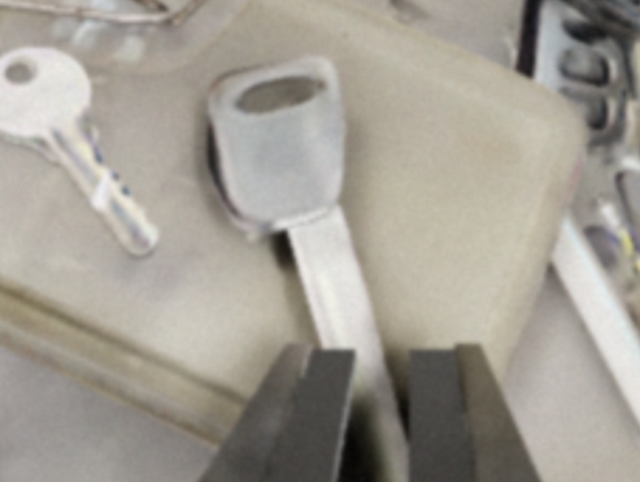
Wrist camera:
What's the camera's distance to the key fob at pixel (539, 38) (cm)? ~25.9 cm.
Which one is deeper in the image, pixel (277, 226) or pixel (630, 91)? Pixel (630, 91).
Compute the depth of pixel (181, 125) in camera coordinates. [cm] ~20.2 cm.
